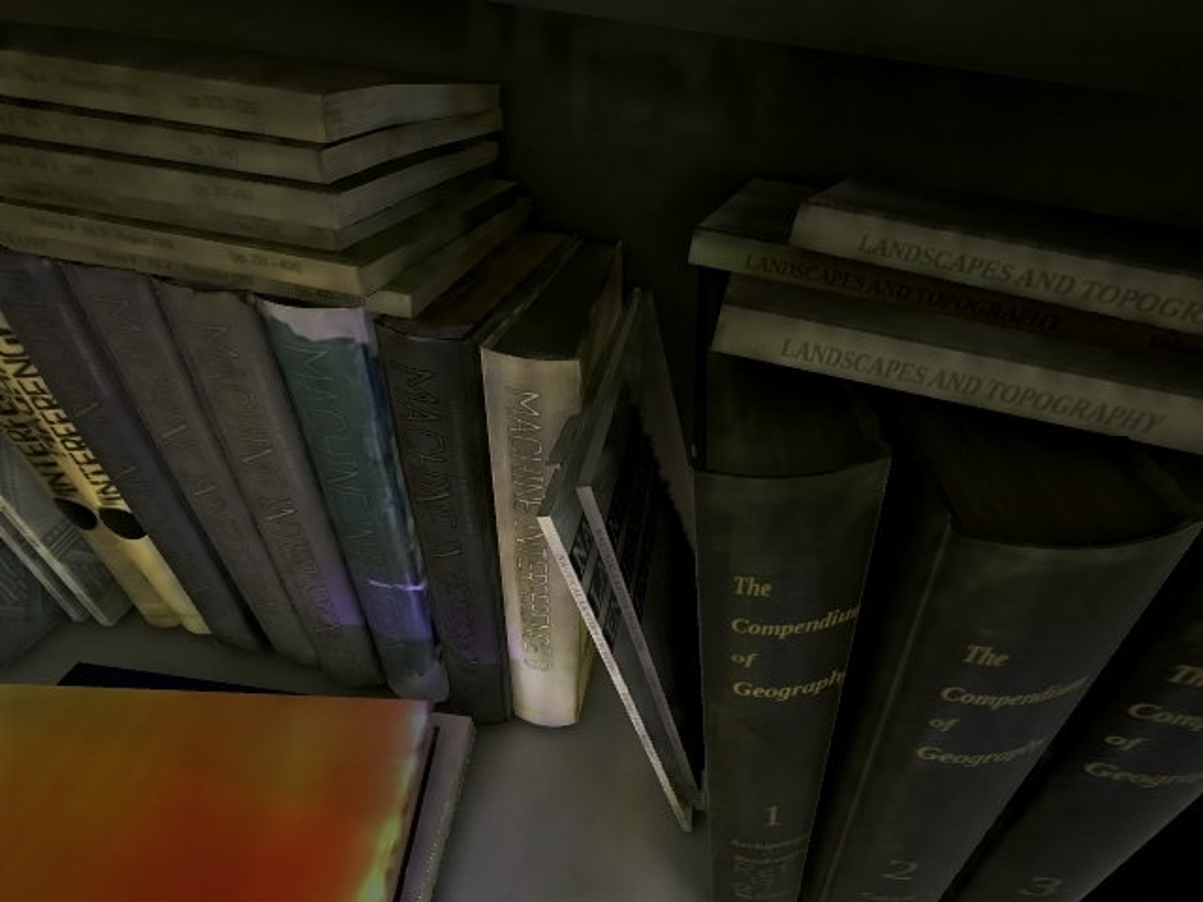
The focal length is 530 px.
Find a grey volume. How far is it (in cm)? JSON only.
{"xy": [55, 333], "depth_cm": 22.1}
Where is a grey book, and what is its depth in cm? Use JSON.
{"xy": [288, 491], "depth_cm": 24.4}
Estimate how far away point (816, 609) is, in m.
0.129
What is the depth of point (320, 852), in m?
0.218
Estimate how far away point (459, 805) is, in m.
0.296
